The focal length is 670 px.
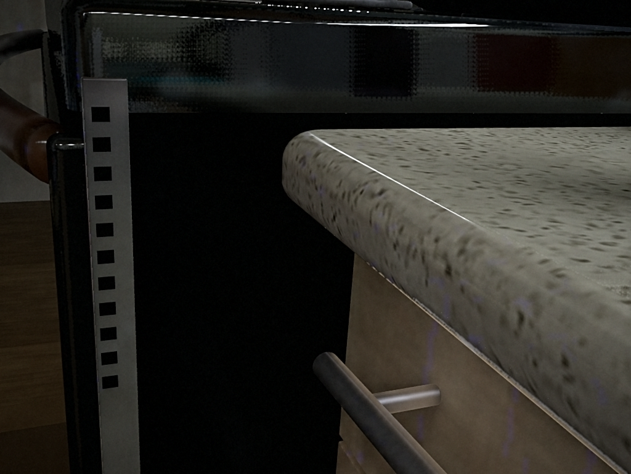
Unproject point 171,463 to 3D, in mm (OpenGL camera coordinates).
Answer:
(-72, -114, -335)

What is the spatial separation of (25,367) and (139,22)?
1.64 meters

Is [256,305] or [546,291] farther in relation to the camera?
[256,305]

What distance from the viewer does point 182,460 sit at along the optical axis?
0.34 metres

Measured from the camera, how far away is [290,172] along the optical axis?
11.37 inches

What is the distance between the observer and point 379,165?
242mm

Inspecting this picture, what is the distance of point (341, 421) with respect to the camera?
1.163 ft

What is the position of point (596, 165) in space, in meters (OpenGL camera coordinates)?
(0.112, 0.028, -0.265)

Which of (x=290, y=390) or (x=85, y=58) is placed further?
(x=290, y=390)

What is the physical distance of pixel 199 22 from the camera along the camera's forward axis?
0.27 m

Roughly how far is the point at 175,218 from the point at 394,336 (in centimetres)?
11.0

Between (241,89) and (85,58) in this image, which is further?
(241,89)

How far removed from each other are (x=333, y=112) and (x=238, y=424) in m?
0.17

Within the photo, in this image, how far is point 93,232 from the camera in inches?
11.14

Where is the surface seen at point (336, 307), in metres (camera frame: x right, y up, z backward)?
(0.011, -0.036, -0.342)

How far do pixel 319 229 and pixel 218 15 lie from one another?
0.11 meters

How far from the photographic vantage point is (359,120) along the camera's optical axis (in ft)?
1.03

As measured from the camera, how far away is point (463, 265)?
0.17 meters

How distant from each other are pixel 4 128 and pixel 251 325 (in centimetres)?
14.4

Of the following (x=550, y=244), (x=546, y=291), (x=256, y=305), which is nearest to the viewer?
(x=546, y=291)

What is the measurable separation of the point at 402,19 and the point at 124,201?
0.15 meters

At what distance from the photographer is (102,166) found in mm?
275

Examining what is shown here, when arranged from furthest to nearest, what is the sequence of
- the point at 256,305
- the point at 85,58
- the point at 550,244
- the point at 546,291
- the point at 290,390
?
the point at 290,390 > the point at 256,305 > the point at 85,58 > the point at 550,244 > the point at 546,291
